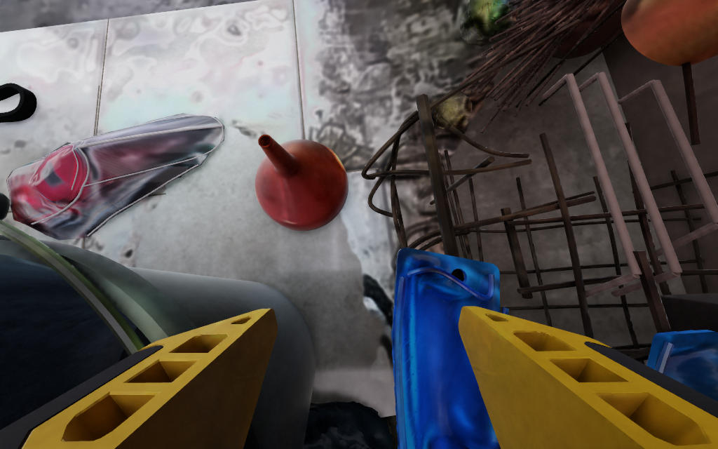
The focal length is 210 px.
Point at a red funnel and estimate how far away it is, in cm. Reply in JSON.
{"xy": [299, 179], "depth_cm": 28.9}
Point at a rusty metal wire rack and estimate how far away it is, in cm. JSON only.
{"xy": [648, 284], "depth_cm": 12.9}
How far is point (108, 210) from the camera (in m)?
0.363
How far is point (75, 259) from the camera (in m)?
0.103
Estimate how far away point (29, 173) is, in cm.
34.7
